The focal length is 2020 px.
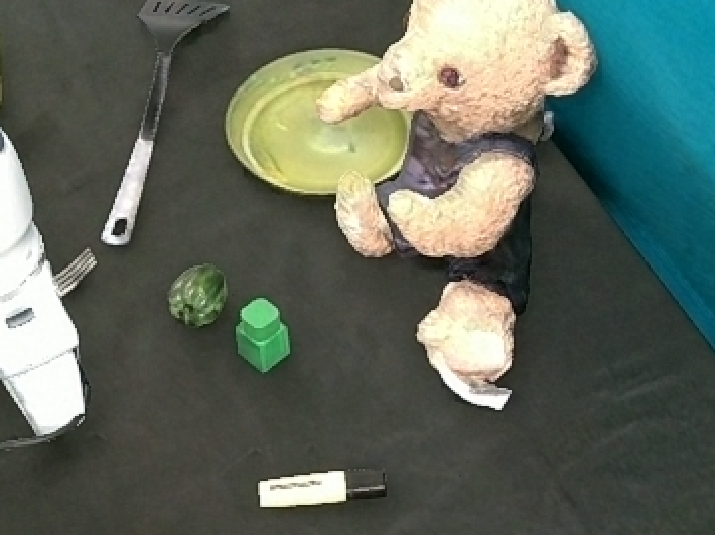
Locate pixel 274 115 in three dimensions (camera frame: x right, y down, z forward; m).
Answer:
(-0.078, -0.143, 1.907)

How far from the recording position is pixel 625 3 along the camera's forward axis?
154.1 centimetres

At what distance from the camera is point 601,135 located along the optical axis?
1799mm

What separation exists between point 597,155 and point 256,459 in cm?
45.0

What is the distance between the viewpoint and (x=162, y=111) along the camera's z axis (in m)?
1.919

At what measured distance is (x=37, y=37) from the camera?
6.533 ft

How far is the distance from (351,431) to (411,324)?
12.3 cm

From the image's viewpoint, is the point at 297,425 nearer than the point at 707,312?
Yes

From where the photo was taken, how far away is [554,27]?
64.83 inches

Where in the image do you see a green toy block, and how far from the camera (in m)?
(268,342), 1.690 m

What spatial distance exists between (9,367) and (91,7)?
2.092ft

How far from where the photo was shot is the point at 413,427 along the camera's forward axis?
1671 millimetres

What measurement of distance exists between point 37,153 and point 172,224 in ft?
0.521

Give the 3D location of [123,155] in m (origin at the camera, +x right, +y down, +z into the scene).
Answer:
(-0.216, -0.104, 1.883)

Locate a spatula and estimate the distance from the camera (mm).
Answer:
(129,194), 1844 mm

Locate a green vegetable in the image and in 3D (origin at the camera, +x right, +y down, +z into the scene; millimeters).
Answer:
[196,290], at (-136, 20, 1716)

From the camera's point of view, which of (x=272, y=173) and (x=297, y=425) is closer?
(x=297, y=425)

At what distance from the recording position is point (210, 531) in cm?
161.2

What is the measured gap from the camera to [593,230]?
71.03 inches

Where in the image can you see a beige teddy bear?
(494, 51)

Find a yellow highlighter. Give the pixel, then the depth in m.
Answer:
[313,483], 1.620 m
